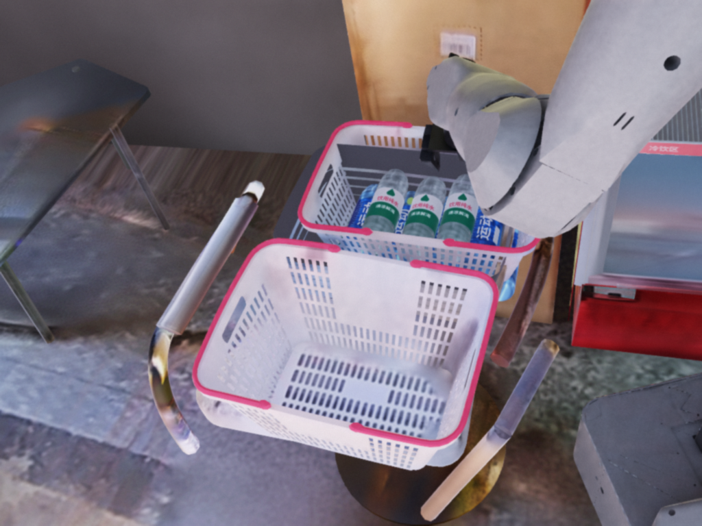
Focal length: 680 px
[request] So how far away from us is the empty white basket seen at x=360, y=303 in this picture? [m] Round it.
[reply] 1.2
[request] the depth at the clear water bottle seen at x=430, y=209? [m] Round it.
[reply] 1.3
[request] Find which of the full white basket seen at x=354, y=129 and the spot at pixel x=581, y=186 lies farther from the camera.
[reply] full white basket seen at x=354, y=129
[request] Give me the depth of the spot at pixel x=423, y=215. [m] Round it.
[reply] 1.3
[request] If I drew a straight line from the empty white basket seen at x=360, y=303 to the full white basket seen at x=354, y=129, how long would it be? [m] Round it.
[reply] 0.4
